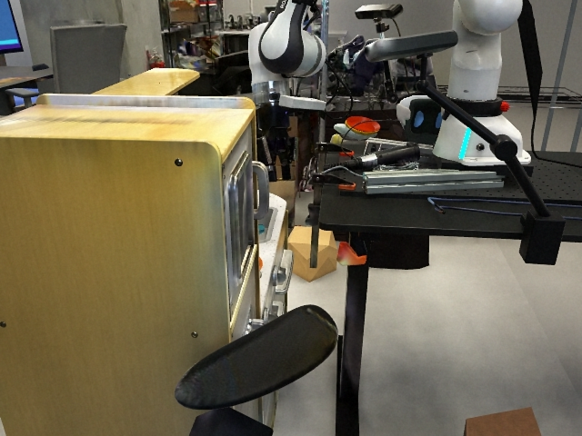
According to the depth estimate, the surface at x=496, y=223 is 1017 millimeters from the camera.
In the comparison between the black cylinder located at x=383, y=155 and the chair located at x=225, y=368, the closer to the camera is the chair.
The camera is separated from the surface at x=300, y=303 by 2101 millimeters.
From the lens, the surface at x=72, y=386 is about 773 millimeters away.
